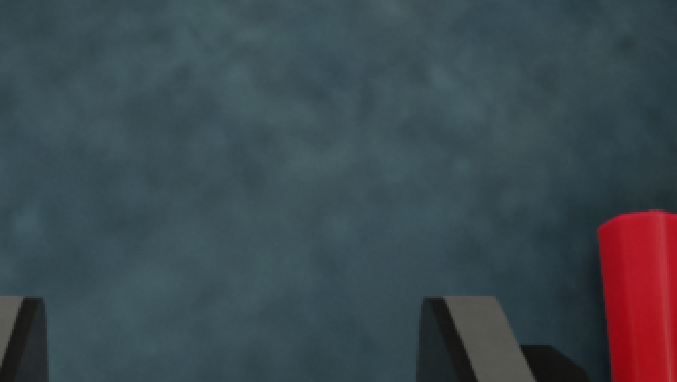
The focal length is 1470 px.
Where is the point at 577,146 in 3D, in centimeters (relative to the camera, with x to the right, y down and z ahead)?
(4.5, -0.8, 28.4)

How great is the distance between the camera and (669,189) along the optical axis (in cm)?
28.2

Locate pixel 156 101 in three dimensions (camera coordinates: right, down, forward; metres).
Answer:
(-0.035, -0.017, 0.282)

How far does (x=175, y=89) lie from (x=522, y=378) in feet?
0.54

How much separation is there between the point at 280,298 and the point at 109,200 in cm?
3.7

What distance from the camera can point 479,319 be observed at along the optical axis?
0.460ft

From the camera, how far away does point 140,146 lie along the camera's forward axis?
27.7cm

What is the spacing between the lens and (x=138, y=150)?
10.91 inches

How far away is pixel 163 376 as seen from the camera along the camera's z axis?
0.26m

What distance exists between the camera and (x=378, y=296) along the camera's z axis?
0.881 feet

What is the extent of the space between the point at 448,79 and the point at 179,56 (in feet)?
0.17

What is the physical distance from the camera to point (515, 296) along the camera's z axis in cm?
27.1

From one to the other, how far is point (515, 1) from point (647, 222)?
2.33 inches

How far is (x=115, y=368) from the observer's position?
0.26 meters

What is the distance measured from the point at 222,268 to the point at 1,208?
0.141 ft

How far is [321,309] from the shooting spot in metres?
0.27

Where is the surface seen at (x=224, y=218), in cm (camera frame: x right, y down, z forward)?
(-2.1, 0.5, 27.3)

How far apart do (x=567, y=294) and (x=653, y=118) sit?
0.135 feet
